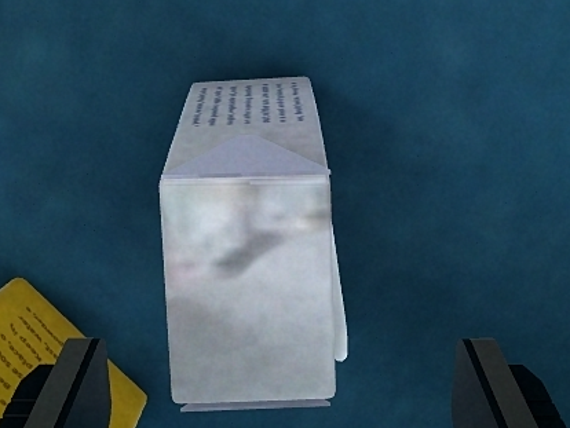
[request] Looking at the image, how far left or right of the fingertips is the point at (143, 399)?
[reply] left by 5.5cm
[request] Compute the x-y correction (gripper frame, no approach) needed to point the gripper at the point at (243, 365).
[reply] left by 1.0cm, down by 1.8cm
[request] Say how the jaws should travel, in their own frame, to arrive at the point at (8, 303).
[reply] left by 9.6cm, down by 4.3cm, forward by 9.4cm
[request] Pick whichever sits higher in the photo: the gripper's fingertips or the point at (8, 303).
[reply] the point at (8, 303)
